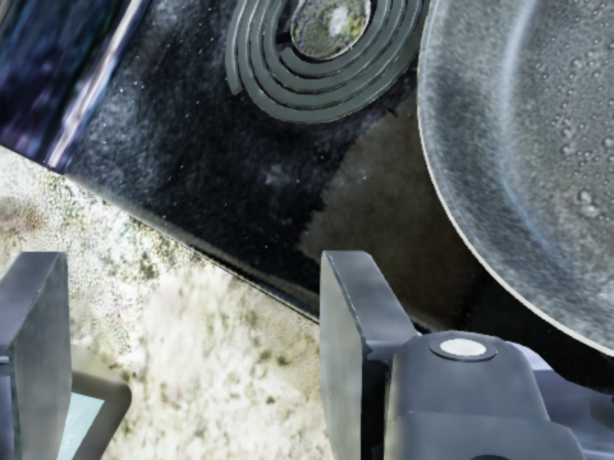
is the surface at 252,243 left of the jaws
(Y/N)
N
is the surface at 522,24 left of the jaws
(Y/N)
N
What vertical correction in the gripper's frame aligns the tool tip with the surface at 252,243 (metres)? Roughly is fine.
0.08 down
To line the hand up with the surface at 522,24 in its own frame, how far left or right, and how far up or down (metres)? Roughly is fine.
0.15 right; 0.04 up
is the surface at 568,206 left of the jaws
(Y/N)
N
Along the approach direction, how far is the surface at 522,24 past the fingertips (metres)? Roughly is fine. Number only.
0.31
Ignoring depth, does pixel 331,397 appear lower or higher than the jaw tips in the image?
lower
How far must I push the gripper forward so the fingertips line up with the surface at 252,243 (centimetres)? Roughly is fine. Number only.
36
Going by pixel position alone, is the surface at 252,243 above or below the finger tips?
above
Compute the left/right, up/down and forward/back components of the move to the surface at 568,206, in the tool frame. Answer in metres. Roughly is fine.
0.15 right; 0.04 down; 0.26 forward
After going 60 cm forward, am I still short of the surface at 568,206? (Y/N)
N
